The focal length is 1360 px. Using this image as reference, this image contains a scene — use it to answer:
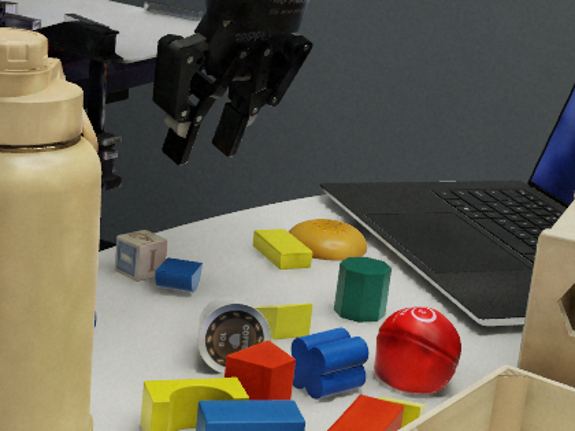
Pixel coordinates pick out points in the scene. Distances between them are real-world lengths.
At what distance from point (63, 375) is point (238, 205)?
6.836ft

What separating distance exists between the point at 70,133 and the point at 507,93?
6.123 ft

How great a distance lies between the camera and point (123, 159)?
287.6cm

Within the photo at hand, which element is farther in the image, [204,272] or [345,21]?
[345,21]

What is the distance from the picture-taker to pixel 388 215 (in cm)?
125.9

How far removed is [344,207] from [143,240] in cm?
26.3

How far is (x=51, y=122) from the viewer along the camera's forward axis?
653 mm

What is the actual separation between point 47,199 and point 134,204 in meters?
2.25

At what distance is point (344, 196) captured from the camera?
1.30 m

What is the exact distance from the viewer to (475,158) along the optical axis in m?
2.51

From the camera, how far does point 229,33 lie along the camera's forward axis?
96.3 cm

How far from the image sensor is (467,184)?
1385mm

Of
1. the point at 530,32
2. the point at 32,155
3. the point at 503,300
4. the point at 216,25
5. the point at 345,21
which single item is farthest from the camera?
the point at 345,21

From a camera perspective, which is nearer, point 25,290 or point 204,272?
point 25,290

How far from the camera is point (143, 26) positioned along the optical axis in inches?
50.41

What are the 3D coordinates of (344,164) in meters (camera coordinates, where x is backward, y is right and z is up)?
(-2.639, 0.110, 0.098)

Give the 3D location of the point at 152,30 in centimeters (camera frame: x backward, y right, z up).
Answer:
(-126.7, -12.5, 17.2)
